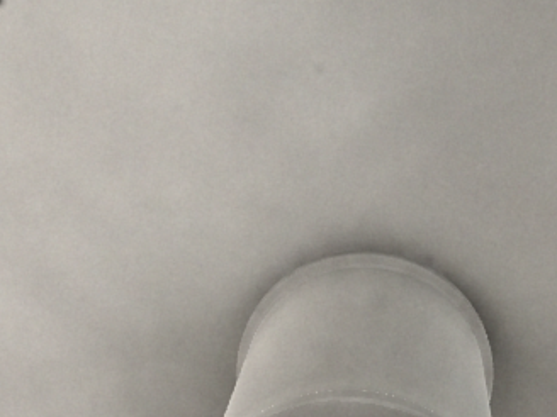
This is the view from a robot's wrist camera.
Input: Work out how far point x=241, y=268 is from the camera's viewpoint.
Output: approximately 13.9 centimetres
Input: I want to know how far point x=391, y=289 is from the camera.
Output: approximately 12.2 centimetres
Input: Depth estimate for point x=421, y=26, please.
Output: approximately 12.5 centimetres
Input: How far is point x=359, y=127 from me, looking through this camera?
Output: approximately 13.0 centimetres
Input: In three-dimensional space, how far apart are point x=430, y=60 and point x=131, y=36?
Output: approximately 5.0 centimetres
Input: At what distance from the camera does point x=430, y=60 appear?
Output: approximately 12.6 centimetres
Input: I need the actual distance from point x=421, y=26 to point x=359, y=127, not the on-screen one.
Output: approximately 2.0 centimetres
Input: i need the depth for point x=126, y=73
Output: approximately 13.4 centimetres
